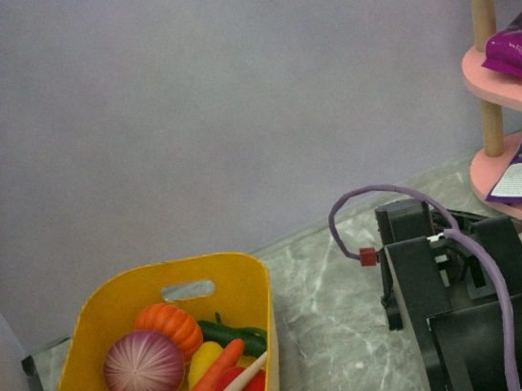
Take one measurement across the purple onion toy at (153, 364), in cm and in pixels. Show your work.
Physical size ≈ 8.7 cm
Edges: (105, 361), (184, 366)
Size in the image = sqrt((184 - 105)^2 + (366 - 361)^2) = 79 px
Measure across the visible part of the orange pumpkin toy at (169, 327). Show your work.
Physical size ≈ 7.8 cm
Edges: (144, 309), (199, 349)
Size in the image = sqrt((199 - 144)^2 + (349 - 309)^2) = 68 px
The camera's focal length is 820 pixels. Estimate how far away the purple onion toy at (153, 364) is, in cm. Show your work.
Distance from the camera = focal length * physical size / size in the image = 820 * 8.7 / 79 = 90.3 cm
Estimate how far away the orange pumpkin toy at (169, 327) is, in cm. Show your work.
Distance from the camera = focal length * physical size / size in the image = 820 * 7.8 / 68 = 94.1 cm
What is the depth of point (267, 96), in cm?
105.9
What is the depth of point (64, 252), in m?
1.044
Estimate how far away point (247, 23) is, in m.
0.997
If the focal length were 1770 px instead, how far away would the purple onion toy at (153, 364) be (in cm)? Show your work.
Distance from the camera = focal length * physical size / size in the image = 1770 * 8.7 / 79 = 194.9 cm
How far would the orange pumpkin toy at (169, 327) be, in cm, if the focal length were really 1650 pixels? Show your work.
Distance from the camera = focal length * physical size / size in the image = 1650 * 7.8 / 68 = 189.3 cm
